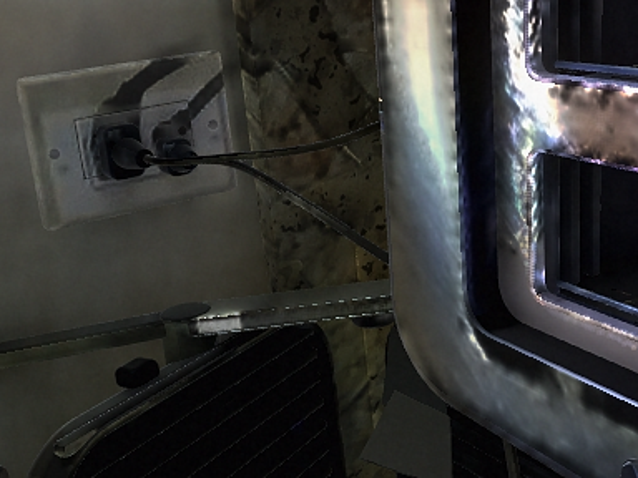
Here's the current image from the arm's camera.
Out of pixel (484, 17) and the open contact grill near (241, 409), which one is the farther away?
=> The open contact grill near (241, 409)
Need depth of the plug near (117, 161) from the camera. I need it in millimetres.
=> 512mm
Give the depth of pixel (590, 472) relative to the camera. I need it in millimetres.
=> 233mm
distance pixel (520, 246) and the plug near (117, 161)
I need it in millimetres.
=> 305mm
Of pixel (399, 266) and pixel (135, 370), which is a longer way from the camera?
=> Pixel (135, 370)
